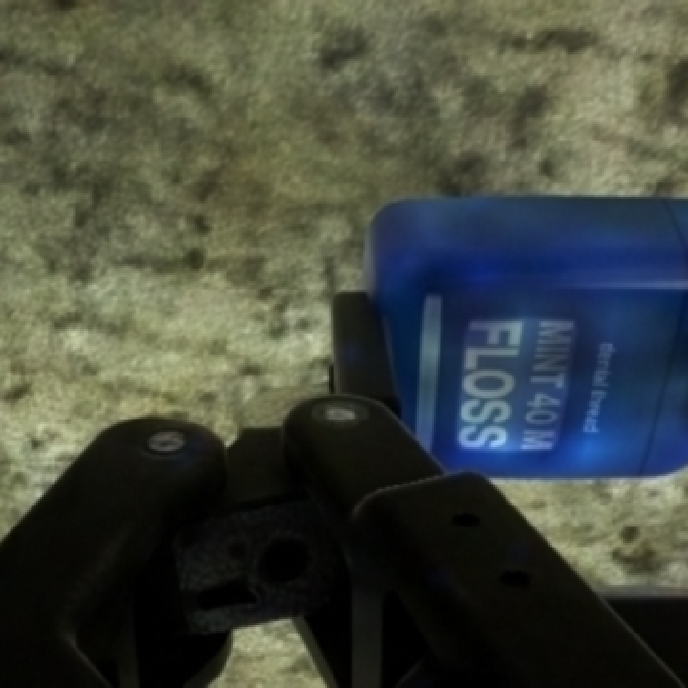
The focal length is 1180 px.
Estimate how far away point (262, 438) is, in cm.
13.4
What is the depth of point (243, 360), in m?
0.25
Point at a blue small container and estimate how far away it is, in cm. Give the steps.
Location: (534, 346)
Edge pixels: (557, 194), (557, 479)
Apparent size = 479 - 194 = 285 px
Physical size ≈ 4.2 cm
Depth = focal length * physical size / apparent size = 1180 * 4.2 / 285 = 17.4 cm
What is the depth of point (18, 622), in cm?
9.4
